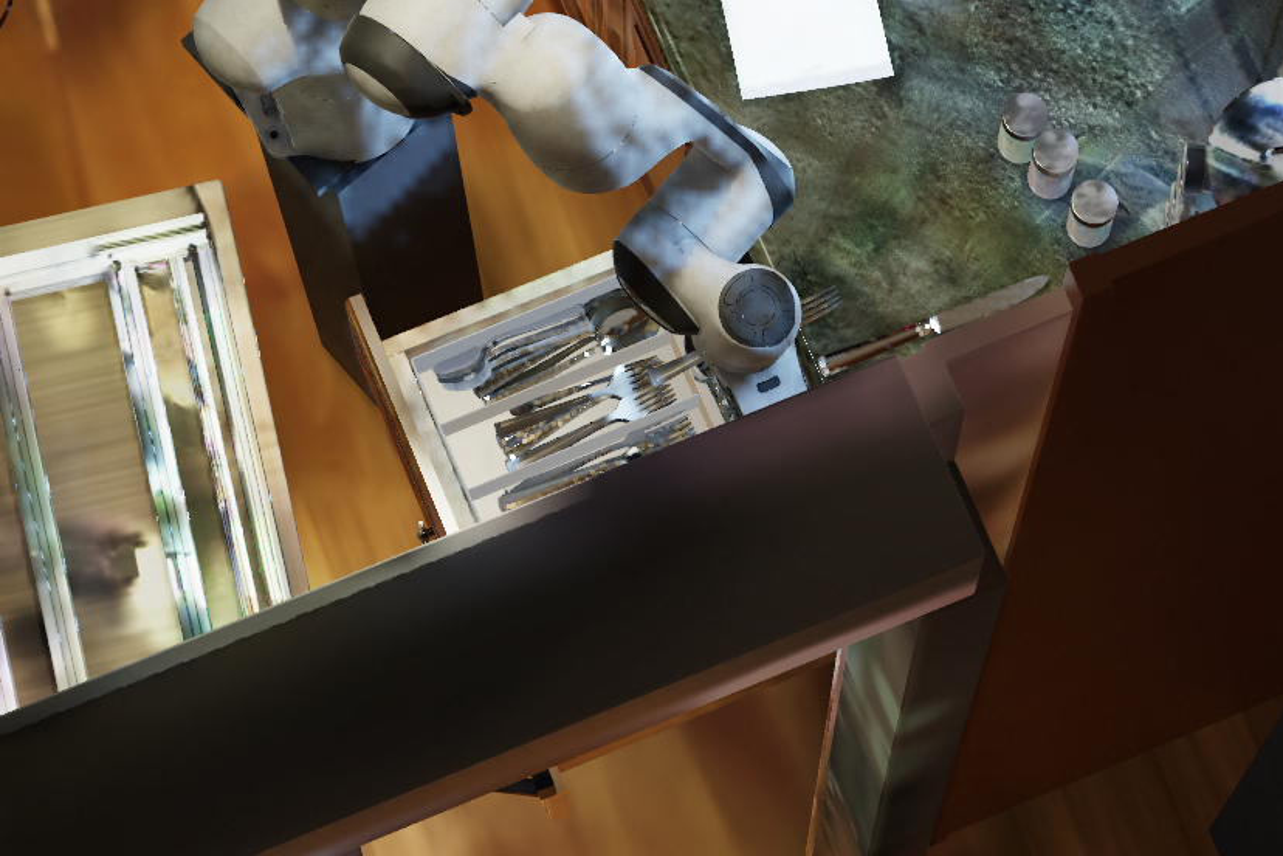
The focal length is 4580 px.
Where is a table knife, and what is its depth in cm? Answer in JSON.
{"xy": [846, 355], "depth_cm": 431.2}
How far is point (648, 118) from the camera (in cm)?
382.9
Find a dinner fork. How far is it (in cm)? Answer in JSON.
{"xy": [567, 467], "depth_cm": 442.3}
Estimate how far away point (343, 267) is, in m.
4.67
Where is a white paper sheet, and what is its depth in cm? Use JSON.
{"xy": [812, 22], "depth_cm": 440.6}
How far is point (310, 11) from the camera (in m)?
3.91
